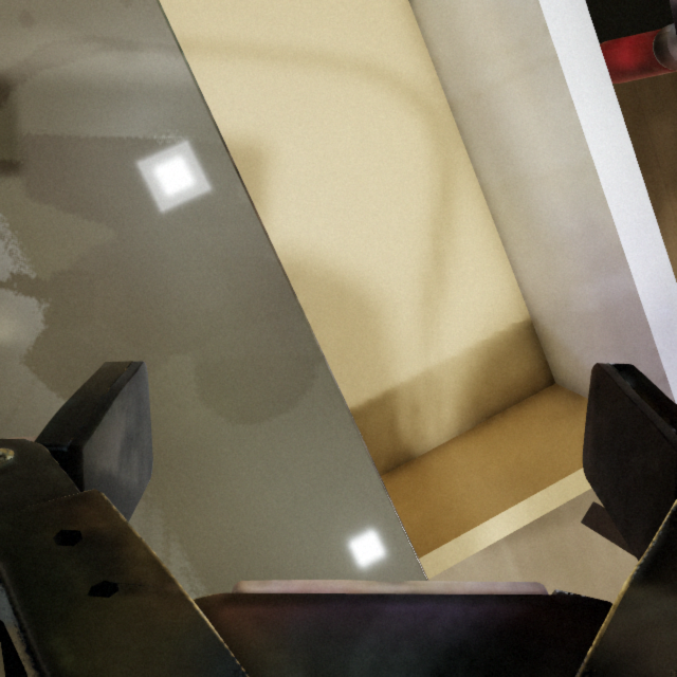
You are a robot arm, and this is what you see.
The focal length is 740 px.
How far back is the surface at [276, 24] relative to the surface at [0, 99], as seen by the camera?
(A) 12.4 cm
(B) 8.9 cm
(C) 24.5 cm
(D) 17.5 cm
(D) 17.5 cm
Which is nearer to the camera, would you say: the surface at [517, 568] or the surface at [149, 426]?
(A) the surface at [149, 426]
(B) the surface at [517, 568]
(A) the surface at [149, 426]
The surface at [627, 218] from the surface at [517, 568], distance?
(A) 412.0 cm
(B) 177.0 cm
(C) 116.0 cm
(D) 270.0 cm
(C) 116.0 cm
